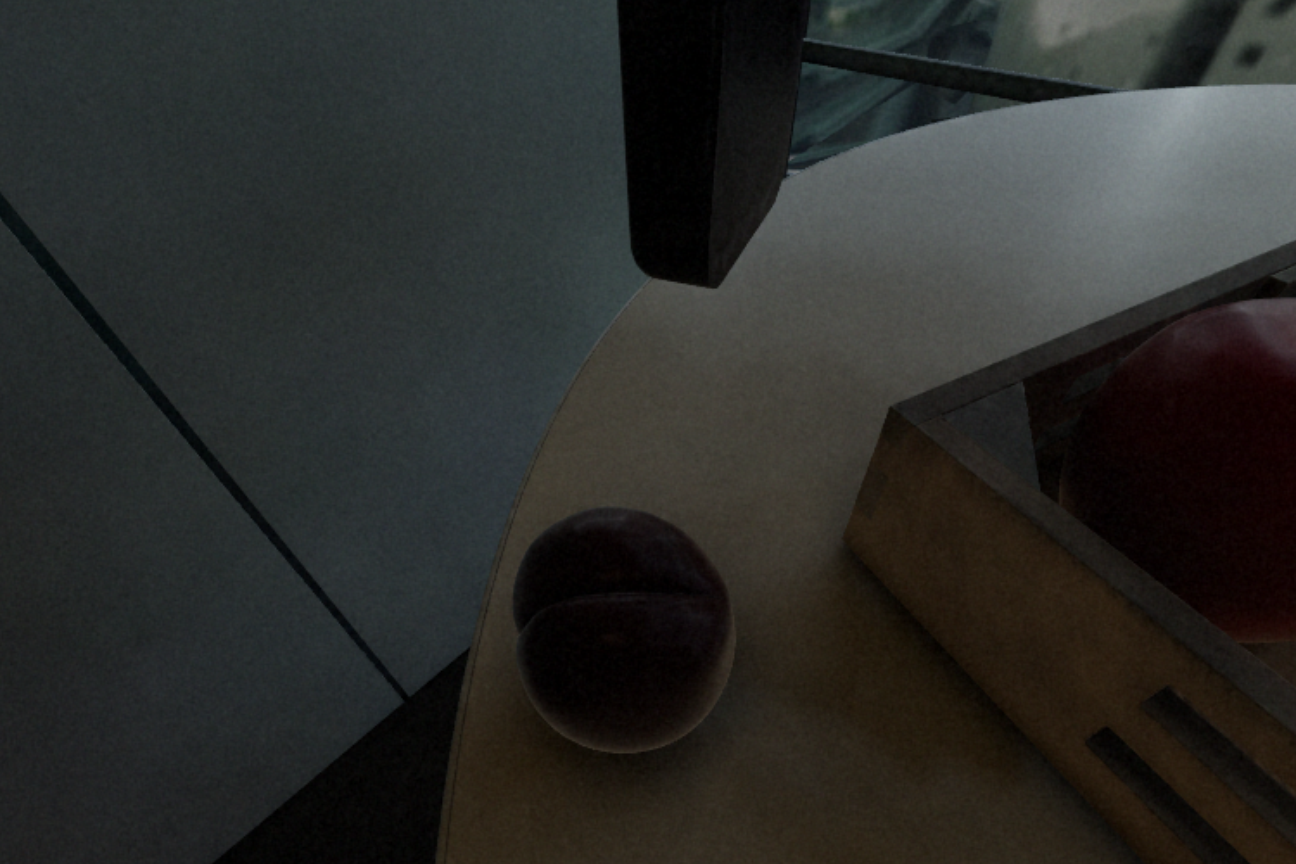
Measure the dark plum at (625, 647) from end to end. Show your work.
True size ≈ 5.3 cm
Edge pixels: (616, 506), (632, 753)
Apparent size = √((632 − 616)² + (753 − 506)²) = 248 px
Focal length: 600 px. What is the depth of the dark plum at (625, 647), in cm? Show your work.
Depth = focal length × true size ÷ apparent size = 600 × 5.3 ÷ 248 = 12.8 cm
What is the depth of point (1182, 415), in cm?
12.5
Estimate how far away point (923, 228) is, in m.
0.320
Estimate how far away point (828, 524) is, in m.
0.196
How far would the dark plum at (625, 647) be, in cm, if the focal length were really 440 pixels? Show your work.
Depth = focal length × true size ÷ apparent size = 440 × 5.3 ÷ 248 = 9.4 cm
